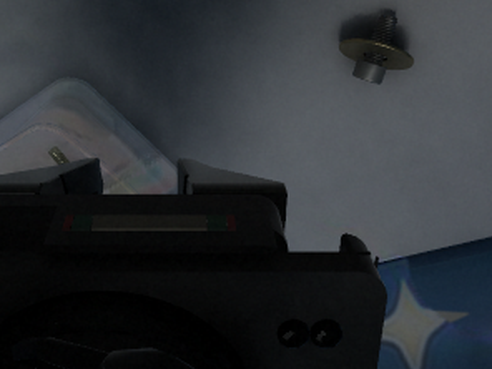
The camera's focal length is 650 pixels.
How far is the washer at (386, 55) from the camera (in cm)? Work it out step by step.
Physical size ≈ 3.2 cm
Opposite edges: (339, 44), (413, 62)
Size in pixels = sqrt((413 - 339)^2 + (62 - 44)^2) = 76 px
Depth = focal length * physical size / size in pixels = 650 * 3.2 / 76 = 27.4 cm
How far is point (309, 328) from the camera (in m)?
0.12
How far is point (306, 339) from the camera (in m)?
0.12
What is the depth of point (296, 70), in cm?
30.8
